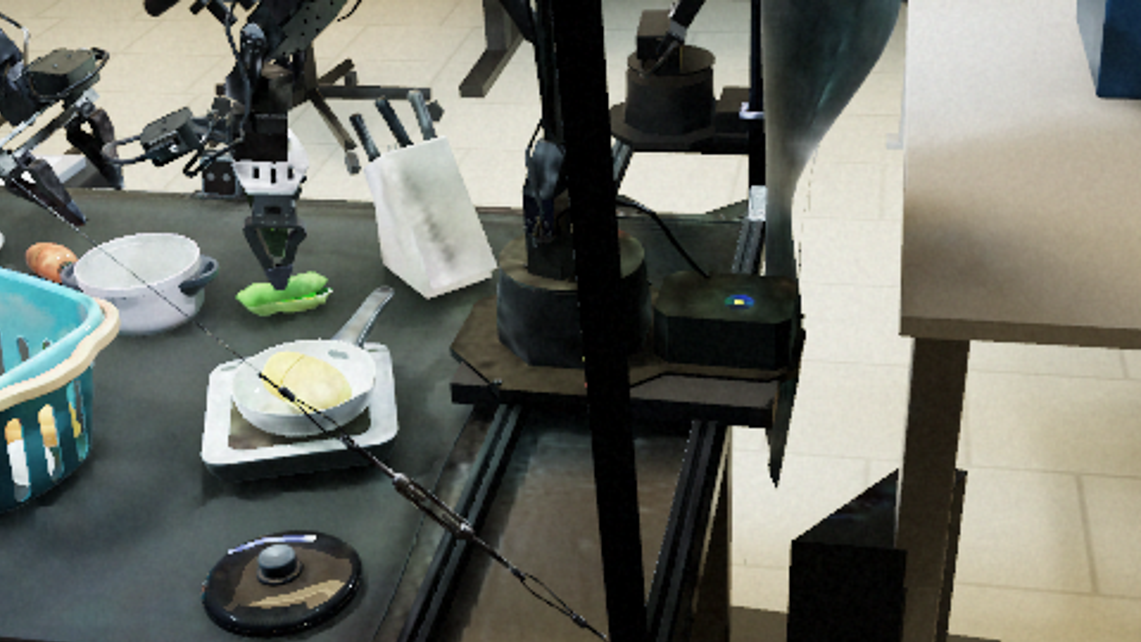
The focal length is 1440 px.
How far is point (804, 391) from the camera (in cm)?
264.0
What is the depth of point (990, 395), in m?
2.603
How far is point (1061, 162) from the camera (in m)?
1.693
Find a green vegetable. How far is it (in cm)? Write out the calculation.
Location: (260, 300)
Edge pixels: (245, 304), (324, 287)
Span in the image = sqrt((324 - 245)**2 + (304 - 287)**2) = 81 px
Physical span ~ 7.6 cm
Depth = focal length * physical span / span in the image = 1440 * 7.6 / 81 = 135.1 cm
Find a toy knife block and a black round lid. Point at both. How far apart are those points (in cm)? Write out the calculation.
Toy knife block: at (445, 236), depth ~ 137.9 cm
Black round lid: at (307, 593), depth ~ 101.1 cm
Offset in the image plane ~ 30.5 cm
Depth offset = 137.9 - 101.1 = 36.8 cm
Total distance = sqrt(offset in the image plane**2 + depth offset**2) = sqrt(30.5**2 + 36.8**2) = 47.8 cm
